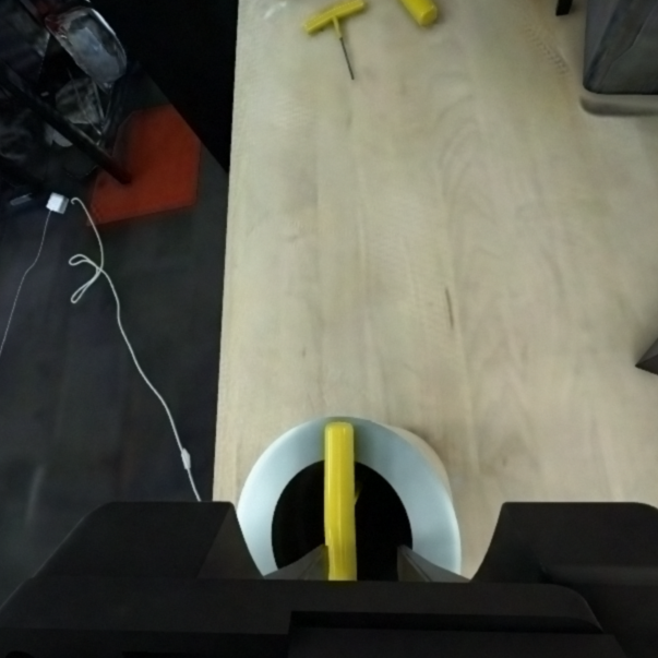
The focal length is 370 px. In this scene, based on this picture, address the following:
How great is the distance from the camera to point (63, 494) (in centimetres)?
142.7

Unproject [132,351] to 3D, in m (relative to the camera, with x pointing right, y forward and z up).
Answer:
(-0.800, 1.514, -0.094)

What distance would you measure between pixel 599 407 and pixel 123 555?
0.327 metres

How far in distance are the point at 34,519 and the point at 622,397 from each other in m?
1.917

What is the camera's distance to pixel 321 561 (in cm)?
11.9

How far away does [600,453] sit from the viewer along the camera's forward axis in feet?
0.873

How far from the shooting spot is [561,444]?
27.5 centimetres

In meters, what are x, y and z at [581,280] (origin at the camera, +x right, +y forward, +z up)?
(0.209, 0.302, 0.040)

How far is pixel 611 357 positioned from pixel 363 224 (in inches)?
9.55

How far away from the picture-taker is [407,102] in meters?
0.402

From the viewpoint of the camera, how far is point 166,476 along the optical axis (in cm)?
132.6

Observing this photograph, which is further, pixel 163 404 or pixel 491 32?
pixel 163 404

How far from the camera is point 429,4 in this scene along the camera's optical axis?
0.406m

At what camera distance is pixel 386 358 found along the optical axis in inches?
13.01

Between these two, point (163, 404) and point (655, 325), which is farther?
point (163, 404)

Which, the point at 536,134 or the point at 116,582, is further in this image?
the point at 536,134

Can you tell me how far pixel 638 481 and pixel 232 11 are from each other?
4.478 feet
